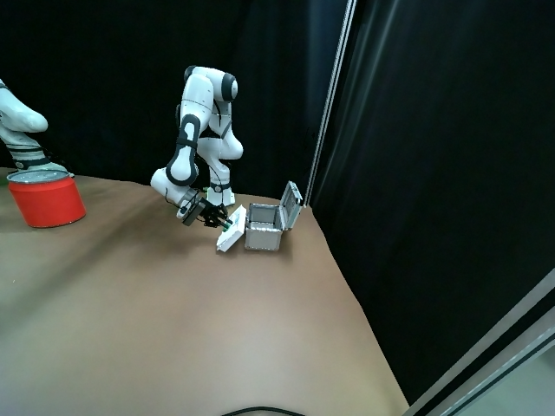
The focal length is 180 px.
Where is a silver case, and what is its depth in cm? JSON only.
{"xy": [291, 201], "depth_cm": 89.0}
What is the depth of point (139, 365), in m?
0.432
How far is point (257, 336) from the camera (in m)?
0.525
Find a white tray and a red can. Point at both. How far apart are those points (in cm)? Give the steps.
White tray: pixel (230, 241), depth ≈ 78.7 cm
Red can: pixel (48, 191), depth ≈ 73.8 cm
Difference across the image ≈ 74.9 cm
Depth difference = 78.7 - 73.8 = 4.9 cm
Straight-line distance = √(difference across the image² + depth difference²) = √(74.9² + 4.9²) = 75.1 cm
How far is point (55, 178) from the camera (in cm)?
74.9
